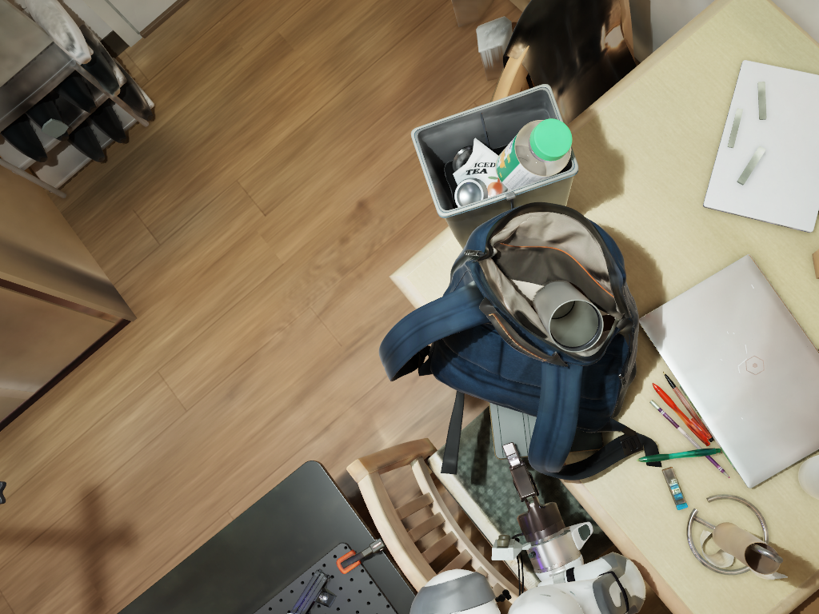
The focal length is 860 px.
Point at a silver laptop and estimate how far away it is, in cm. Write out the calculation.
Location: (717, 358)
Edge pixels: (695, 285), (806, 455)
Apparent size = sqrt((806 - 695)^2 + (455 - 285)^2) = 203 px
Physical size: about 34.5 cm
Distance from the camera = focal length * physical size / apparent size = 860 * 34.5 / 203 = 146.2 cm
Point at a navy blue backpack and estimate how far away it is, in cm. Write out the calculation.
Location: (497, 283)
Edge pixels: (479, 225), (546, 474)
Apparent size = sqrt((546 - 479)^2 + (474 - 225)^2) = 258 px
Physical size: about 41.8 cm
Distance from the camera = focal length * physical size / apparent size = 860 * 41.8 / 258 = 139.3 cm
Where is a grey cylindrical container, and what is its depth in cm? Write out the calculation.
Location: (584, 329)
Edge pixels: (548, 334), (585, 297)
Apparent size = sqrt((585 - 548)^2 + (334 - 297)^2) = 52 px
Physical size: about 7.7 cm
Distance from the camera = focal length * physical size / apparent size = 860 * 7.7 / 52 = 127.3 cm
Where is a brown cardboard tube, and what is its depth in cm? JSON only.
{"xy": [761, 564], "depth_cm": 127.0}
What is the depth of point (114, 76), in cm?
240.4
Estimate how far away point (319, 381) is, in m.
2.442
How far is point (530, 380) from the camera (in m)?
1.439
